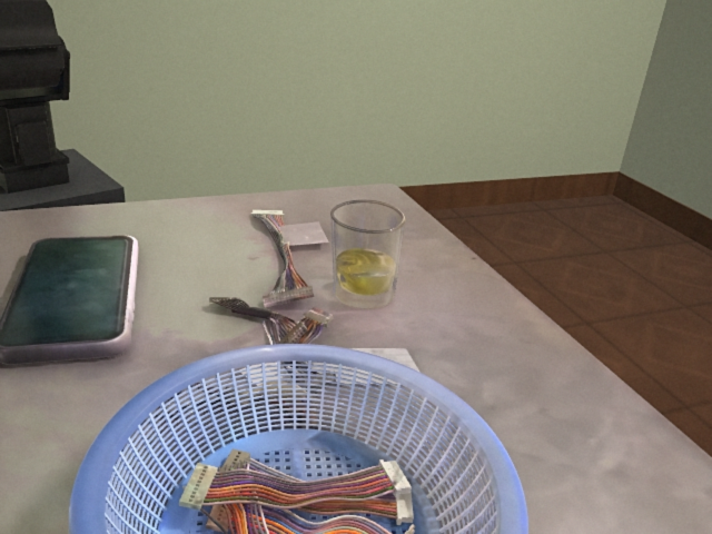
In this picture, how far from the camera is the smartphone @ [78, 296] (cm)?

45.5 centimeters

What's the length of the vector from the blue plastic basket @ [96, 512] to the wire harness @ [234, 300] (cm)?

22.4 centimeters

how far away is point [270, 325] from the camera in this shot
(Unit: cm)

46.3 centimeters

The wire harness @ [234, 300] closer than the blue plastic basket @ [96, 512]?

no

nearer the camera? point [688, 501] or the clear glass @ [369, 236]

point [688, 501]

